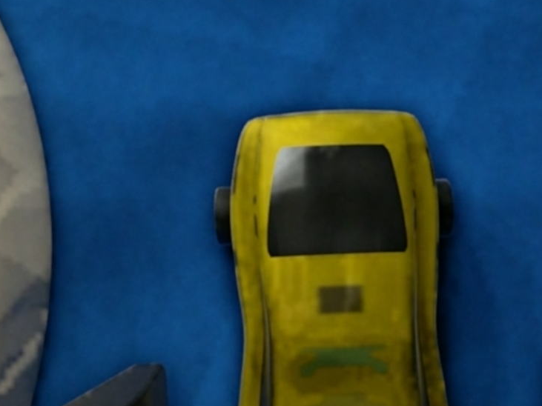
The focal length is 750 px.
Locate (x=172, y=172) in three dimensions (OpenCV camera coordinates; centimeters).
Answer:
(-1.7, -0.5, 13.1)

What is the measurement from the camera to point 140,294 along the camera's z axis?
0.417ft

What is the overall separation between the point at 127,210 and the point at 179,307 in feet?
0.062

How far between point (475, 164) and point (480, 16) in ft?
0.090

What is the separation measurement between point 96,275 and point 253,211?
0.033m

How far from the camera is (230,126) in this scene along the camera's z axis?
5.18 inches

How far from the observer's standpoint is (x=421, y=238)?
0.368 ft

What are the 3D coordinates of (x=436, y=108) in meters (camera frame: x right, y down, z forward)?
(0.029, -0.017, 0.130)

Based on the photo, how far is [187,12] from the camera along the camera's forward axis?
0.136 m

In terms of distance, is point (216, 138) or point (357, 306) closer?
point (357, 306)

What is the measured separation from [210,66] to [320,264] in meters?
0.046

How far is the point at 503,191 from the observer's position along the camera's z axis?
12.7 cm

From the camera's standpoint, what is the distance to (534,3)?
0.132 m

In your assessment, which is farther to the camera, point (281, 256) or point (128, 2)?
point (128, 2)

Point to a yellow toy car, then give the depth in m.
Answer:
(373, 204), 0.108 m

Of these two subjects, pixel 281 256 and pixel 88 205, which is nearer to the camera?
pixel 281 256

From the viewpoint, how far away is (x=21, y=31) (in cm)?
13.7

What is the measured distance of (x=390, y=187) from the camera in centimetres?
10.9
